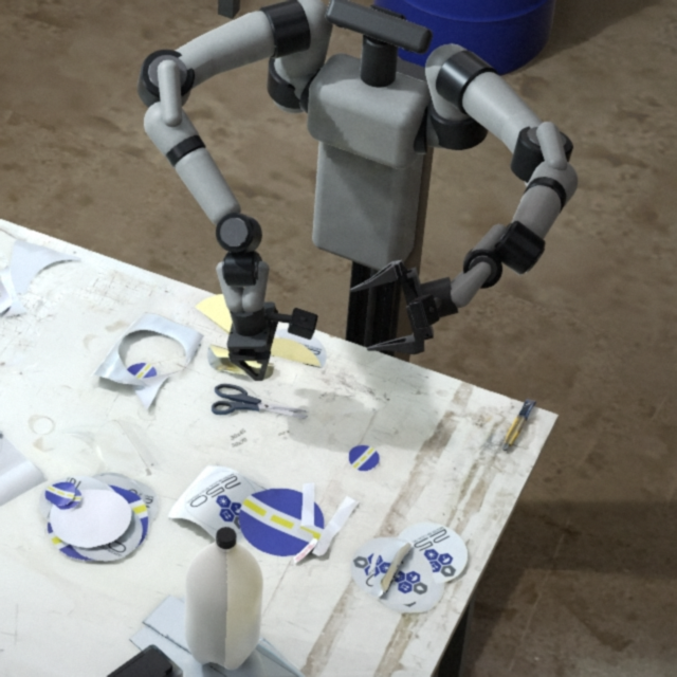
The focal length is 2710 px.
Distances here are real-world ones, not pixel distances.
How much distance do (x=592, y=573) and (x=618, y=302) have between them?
0.77 m

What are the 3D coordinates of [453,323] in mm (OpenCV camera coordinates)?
(253, -34, 5976)

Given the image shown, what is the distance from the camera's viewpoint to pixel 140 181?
6221 millimetres

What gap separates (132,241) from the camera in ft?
19.98

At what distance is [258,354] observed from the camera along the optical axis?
14.485 feet

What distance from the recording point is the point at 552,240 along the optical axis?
20.236ft

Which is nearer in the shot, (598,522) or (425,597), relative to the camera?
(425,597)

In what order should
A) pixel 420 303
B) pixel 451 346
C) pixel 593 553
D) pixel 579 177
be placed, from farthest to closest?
pixel 579 177 → pixel 451 346 → pixel 593 553 → pixel 420 303

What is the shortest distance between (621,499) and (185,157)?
5.493 feet

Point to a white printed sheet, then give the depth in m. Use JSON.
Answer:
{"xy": [220, 497], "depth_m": 4.360}

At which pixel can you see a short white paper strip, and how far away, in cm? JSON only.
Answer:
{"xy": [310, 522], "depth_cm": 436.4}

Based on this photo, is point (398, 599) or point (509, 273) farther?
point (509, 273)

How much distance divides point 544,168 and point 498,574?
1527 mm

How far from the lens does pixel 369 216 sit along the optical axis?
467.5 cm

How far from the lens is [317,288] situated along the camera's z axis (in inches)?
237.19

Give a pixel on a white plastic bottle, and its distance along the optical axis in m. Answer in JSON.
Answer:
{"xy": [226, 643], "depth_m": 4.074}

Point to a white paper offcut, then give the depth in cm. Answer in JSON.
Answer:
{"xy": [191, 343], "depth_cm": 460.7}

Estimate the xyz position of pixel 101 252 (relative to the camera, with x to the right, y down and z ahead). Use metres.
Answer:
(-0.530, -0.193, 6.061)

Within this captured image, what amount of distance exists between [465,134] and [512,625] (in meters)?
1.33

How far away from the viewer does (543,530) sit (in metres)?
5.59

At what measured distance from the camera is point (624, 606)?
5.47 metres
